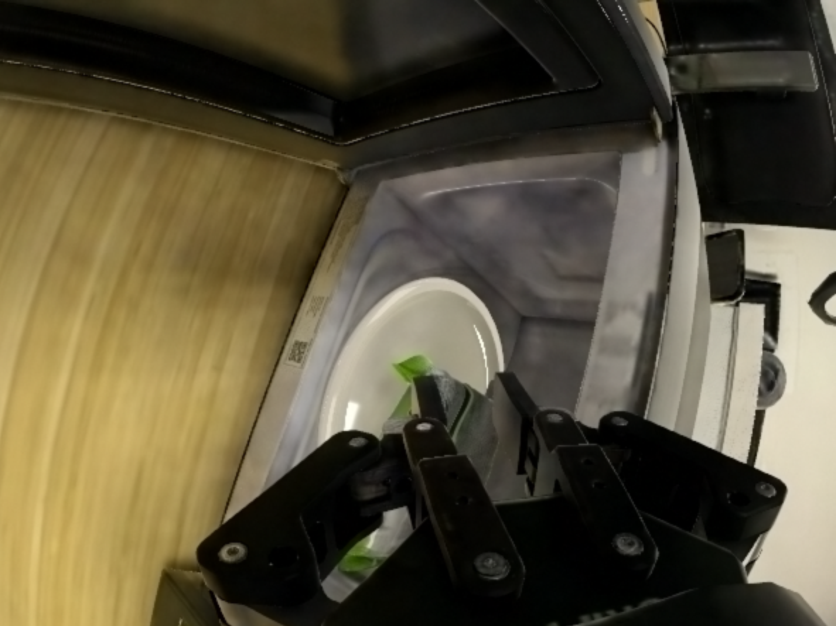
Is it an upward or downward move in the gripper's image to point at the surface at 392,98?
a) up b) down
a) up
The surface at 343,158, relative to the gripper: left side or right side?
a) left b) right
a) left
How far should I advance the hand so its fingertips are level with the surface at 204,597?
a) 1.5 cm b) 3.6 cm c) 2.3 cm d) 5.6 cm
b) 3.6 cm
Which way to the surface at 392,98 from the tool tip, left or right?
a) left b) right
a) left
In the image from the wrist camera, what shift lines the gripper up on the surface at 204,597?
a) right by 14.7 cm, down by 16.6 cm b) left by 14.7 cm, up by 16.6 cm c) right by 14.7 cm, up by 16.6 cm d) left by 14.7 cm, down by 16.6 cm
d) left by 14.7 cm, down by 16.6 cm
Looking at the wrist camera feed, what's the up/down separation between the surface at 343,158 and the gripper's pointing line?
a) down by 10.3 cm b) up by 10.3 cm
b) up by 10.3 cm
What advance is still needed to bring the fingertips level with the surface at 343,158?
a) 118.7 cm b) 64.0 cm c) 34.5 cm d) 18.6 cm
d) 18.6 cm
